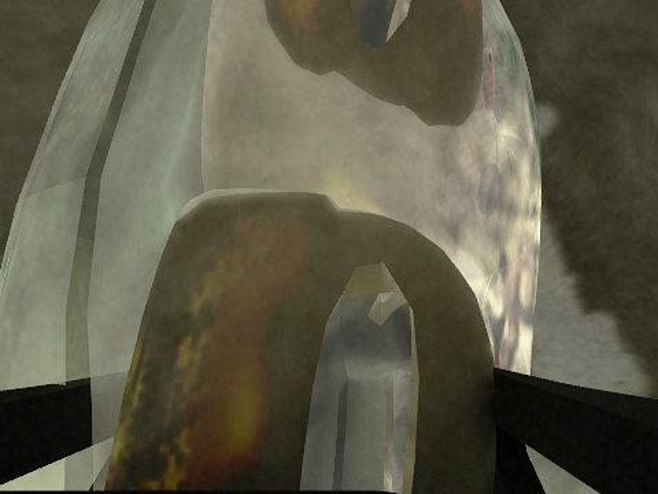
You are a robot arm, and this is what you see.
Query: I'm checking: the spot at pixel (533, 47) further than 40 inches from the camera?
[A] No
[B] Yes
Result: A
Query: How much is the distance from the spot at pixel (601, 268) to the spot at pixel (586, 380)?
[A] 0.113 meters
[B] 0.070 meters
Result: A
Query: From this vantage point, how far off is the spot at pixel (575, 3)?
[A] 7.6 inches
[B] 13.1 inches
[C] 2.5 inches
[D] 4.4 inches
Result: B
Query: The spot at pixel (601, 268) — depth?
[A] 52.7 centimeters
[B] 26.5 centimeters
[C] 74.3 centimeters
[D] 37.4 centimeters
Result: A
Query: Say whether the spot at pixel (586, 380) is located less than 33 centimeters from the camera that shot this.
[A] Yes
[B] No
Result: B
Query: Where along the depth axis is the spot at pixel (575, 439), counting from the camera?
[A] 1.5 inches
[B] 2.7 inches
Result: B
